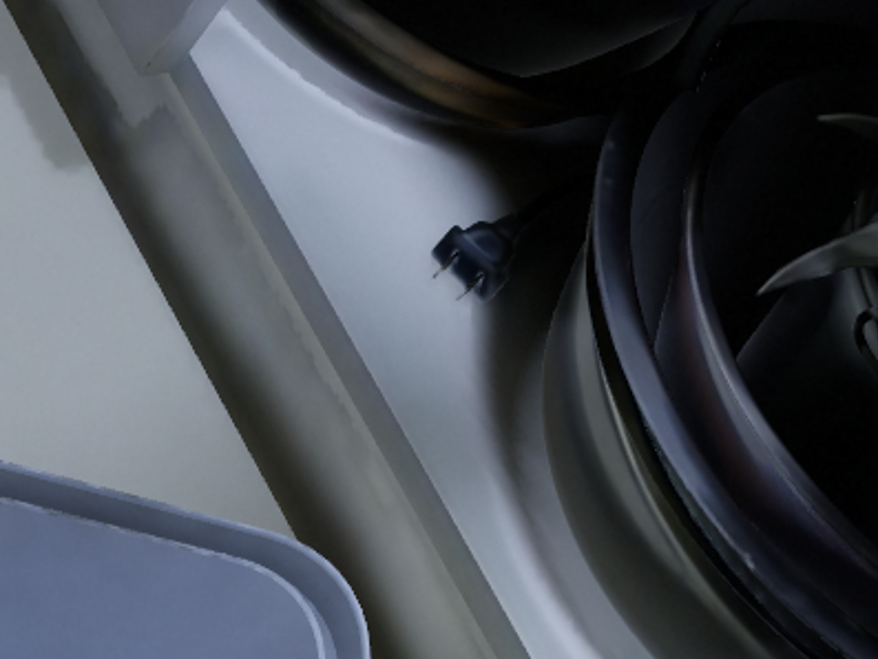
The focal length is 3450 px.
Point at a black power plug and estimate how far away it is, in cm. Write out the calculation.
Location: (463, 259)
Edges: (453, 225), (508, 280)
Size in pixels = √((508 - 453)² + (280 - 225)²) = 78 px
Actual size ≈ 3.0 cm
Distance from the camera = focal length × actual size / size in pixels = 3450 × 3.0 / 78 = 132.7 cm
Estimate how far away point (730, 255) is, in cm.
138.1
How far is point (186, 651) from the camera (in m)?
1.209
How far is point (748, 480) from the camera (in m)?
1.240
